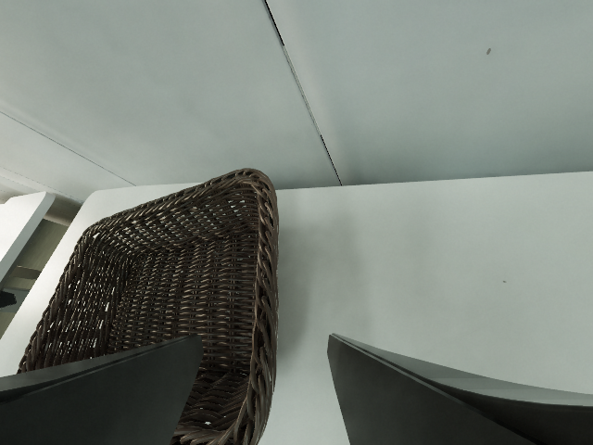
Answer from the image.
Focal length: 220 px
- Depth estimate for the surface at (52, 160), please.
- 39 cm
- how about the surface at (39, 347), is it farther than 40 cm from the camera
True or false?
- false
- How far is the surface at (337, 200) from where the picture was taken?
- 22 cm
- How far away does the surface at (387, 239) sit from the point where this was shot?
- 19 cm
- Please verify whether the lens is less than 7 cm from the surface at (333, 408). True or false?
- false
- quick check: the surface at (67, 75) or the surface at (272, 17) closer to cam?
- the surface at (272, 17)
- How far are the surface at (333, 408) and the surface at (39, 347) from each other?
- 31 cm
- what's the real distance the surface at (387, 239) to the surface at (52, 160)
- 61 cm
